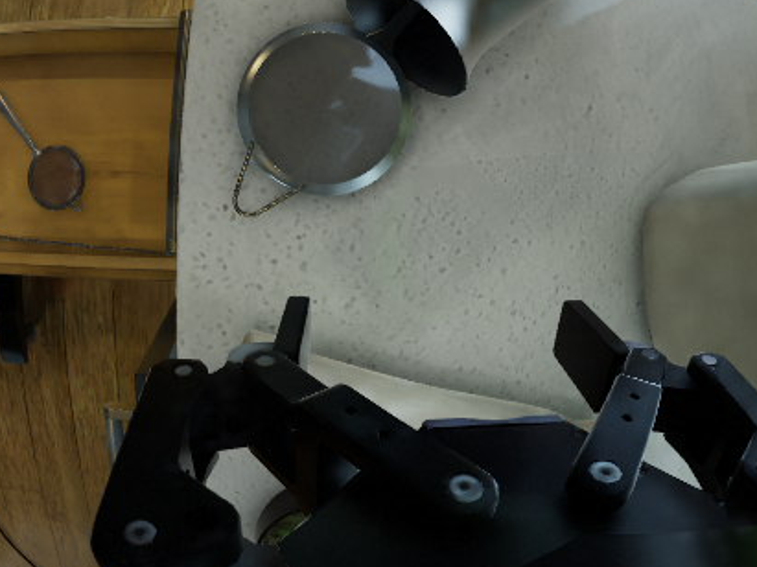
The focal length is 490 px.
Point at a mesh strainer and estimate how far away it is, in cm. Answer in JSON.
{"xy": [310, 94], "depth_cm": 20.8}
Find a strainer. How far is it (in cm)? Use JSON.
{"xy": [56, 175], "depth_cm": 50.3}
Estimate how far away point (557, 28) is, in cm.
29.3
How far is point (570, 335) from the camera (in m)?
0.15
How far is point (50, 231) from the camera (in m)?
0.52
